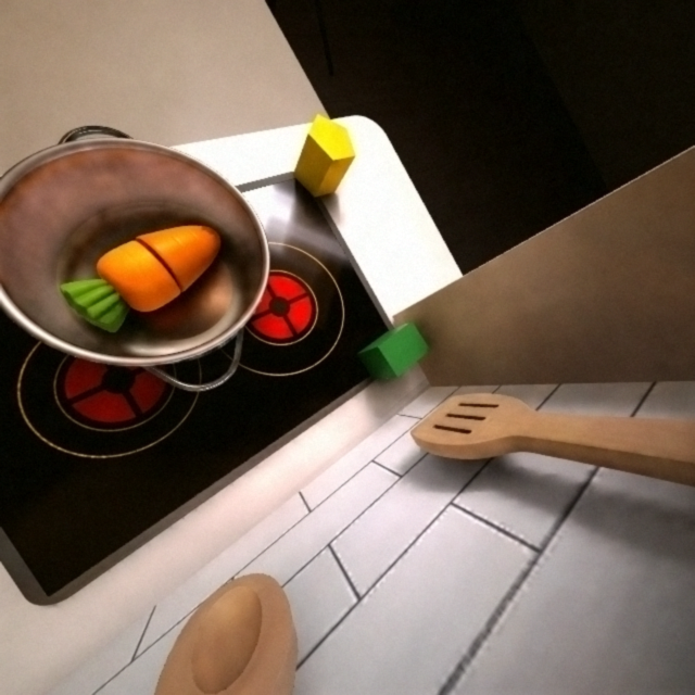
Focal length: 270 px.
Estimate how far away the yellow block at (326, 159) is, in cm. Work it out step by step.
Physical size ~ 3.9 cm
Opposite edges: (303, 148), (347, 170)
Size in the image = sqrt((347 - 303)**2 + (170 - 148)**2) = 49 px
Depth = focal length * physical size / size in the image = 270 * 3.9 / 49 = 21.5 cm
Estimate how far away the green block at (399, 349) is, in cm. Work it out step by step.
Physical size ~ 5.1 cm
Opposite edges: (368, 370), (420, 335)
Size in the image = sqrt((420 - 368)**2 + (370 - 335)**2) = 63 px
Depth = focal length * physical size / size in the image = 270 * 5.1 / 63 = 21.9 cm
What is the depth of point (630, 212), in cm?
9.9
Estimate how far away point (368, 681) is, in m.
0.072
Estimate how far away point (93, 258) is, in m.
0.171
